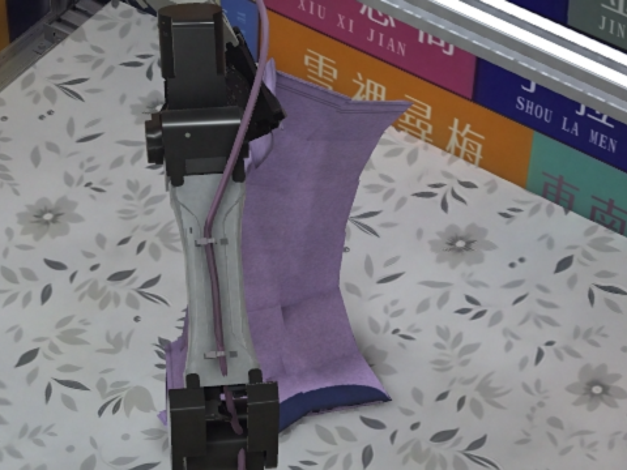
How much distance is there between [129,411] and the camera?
2.433m

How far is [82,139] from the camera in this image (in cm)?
273.9

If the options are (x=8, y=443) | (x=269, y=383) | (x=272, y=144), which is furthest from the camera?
(x=8, y=443)

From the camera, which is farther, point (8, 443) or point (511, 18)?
point (8, 443)

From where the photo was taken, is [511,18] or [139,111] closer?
[511,18]

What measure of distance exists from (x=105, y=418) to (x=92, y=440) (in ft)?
0.109

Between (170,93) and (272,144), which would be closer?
(170,93)

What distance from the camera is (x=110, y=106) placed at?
2.782 m

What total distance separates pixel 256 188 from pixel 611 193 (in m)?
0.486

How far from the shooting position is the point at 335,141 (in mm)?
2320

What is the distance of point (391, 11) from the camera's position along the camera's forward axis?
4.966ft

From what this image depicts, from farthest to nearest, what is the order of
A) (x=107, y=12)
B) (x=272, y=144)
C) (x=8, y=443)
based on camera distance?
1. (x=107, y=12)
2. (x=8, y=443)
3. (x=272, y=144)

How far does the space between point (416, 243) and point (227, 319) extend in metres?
0.778

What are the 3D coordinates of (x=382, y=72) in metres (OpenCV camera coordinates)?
(0.083, -0.196, 2.719)

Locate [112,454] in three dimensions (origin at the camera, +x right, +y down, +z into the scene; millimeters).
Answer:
(-212, 233, 2391)

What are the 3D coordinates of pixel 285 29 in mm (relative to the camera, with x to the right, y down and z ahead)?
(-35, -253, 2777)

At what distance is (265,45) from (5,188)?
2.787ft

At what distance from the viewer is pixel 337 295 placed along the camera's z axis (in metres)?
2.483

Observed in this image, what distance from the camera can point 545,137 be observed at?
2623 mm

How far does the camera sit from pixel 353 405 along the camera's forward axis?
243.7 cm

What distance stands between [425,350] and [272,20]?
51.3cm

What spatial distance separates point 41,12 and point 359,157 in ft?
2.499

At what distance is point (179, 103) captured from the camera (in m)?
1.943
